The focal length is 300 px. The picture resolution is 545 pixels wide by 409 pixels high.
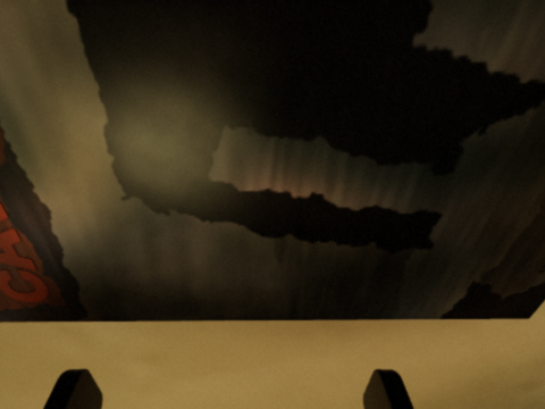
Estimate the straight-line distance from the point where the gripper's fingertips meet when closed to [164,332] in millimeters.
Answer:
46

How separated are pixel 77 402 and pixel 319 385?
0.119 meters

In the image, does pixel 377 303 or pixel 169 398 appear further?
pixel 169 398

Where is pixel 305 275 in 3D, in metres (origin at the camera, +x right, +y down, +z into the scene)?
(0.008, 0.017, 0.075)

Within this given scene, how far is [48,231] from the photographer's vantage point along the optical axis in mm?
64

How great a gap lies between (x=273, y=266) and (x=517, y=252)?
2.18 inches

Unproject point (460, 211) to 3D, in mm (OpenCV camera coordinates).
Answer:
(39, 2, 66)

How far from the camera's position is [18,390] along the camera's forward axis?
6.19 inches

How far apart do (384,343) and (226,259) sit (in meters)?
0.106

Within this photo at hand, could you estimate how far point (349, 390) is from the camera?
0.539 feet

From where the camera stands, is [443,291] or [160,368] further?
[160,368]

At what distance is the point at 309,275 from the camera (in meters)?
0.075

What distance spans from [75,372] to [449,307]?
105 millimetres

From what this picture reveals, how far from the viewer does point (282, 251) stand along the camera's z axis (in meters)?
0.070

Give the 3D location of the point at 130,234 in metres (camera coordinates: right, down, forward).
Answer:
(-0.032, 0.007, 0.065)

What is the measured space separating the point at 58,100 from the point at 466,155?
73mm

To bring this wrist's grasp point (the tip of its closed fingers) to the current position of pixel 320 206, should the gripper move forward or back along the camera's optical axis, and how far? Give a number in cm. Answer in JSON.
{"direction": "back", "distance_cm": 4.1}

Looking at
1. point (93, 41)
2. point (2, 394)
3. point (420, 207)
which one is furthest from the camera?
point (2, 394)

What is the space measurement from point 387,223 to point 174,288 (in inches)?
2.09

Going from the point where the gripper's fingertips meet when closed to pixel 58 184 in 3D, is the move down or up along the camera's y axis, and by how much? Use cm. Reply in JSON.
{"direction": "up", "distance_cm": 5.2}

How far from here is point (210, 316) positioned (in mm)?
82

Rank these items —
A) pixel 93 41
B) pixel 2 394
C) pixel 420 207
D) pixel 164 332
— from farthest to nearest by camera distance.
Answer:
pixel 2 394 > pixel 164 332 > pixel 420 207 > pixel 93 41

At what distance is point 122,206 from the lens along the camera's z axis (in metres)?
0.061

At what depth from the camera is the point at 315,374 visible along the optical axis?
0.155 metres

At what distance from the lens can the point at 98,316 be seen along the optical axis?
0.264 ft

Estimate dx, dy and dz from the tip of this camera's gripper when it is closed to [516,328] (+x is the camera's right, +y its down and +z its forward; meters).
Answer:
(0.117, 0.005, 0.034)

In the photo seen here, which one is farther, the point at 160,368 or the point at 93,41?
the point at 160,368
